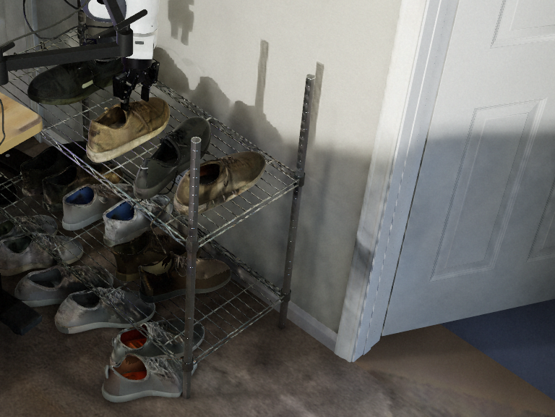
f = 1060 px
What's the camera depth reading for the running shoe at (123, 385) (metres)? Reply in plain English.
Its depth is about 2.82m.
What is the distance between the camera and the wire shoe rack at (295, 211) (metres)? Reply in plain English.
It's 2.80m away.
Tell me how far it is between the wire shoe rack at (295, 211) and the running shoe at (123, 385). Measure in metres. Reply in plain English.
Roughly 0.65m.
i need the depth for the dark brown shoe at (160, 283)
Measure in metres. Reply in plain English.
The camera is 2.91m from the dark brown shoe at (160, 283).
